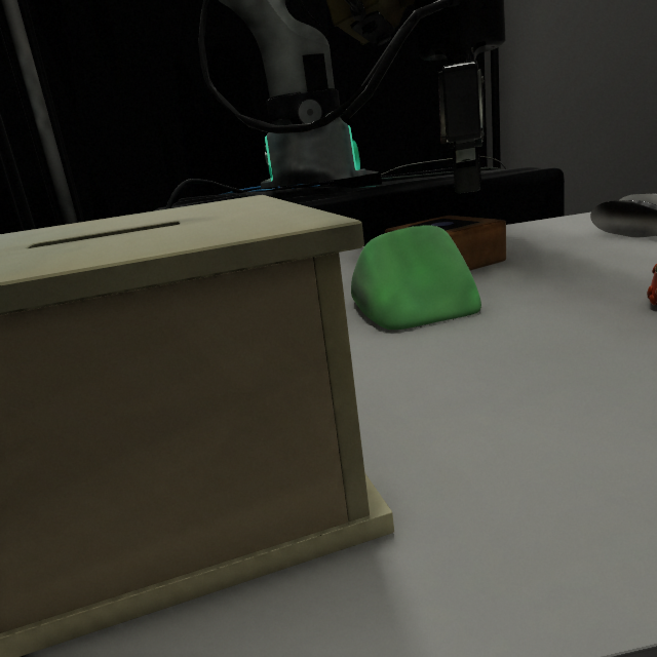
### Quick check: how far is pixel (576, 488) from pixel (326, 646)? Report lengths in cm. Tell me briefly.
That's roughly 11.0 cm.

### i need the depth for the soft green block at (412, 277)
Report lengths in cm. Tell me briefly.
Around 39.4 cm.

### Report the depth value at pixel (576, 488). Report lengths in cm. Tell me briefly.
20.3 cm from the camera.

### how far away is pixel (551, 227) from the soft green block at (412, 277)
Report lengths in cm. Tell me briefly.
~35.7 cm

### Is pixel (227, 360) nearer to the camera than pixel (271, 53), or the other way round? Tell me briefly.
Pixel (227, 360) is closer.

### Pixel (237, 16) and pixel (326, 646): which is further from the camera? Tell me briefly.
I think pixel (237, 16).

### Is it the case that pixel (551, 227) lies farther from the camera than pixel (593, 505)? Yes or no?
Yes

